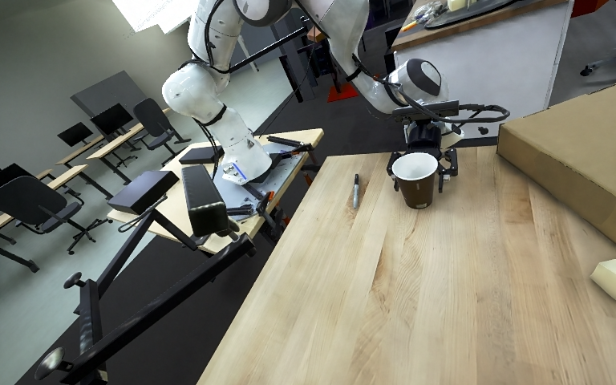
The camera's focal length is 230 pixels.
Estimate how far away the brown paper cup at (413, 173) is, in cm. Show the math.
Physical span ≈ 12.6 cm
Edge pixels: (409, 206), (416, 152)
Span in pixels = sqrt((416 - 409)^2 + (206 - 152)^2) = 54 px
Distance = focal length * physical span / span in pixels = 230 * 12.6 / 54 = 53.7 cm
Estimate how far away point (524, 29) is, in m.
1.21
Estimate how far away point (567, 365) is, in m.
0.29
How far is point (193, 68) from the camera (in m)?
0.65
